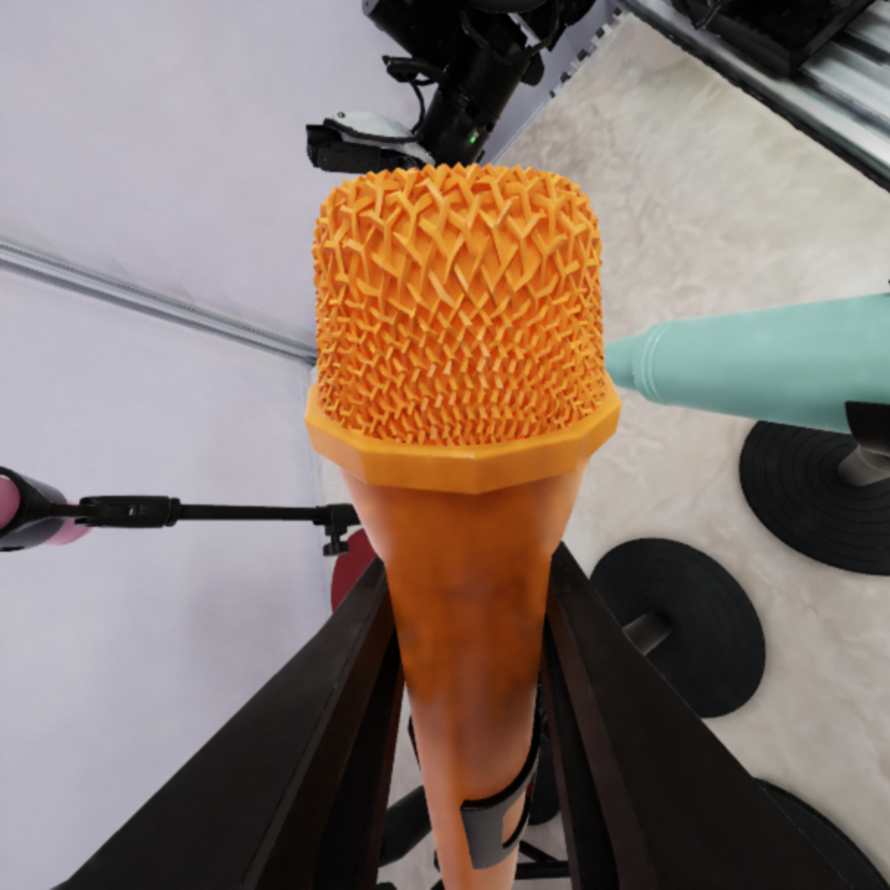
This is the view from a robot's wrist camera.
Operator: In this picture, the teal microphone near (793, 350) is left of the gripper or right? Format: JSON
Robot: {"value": "right"}
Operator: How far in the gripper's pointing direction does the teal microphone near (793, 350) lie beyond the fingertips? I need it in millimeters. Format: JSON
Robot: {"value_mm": 16}
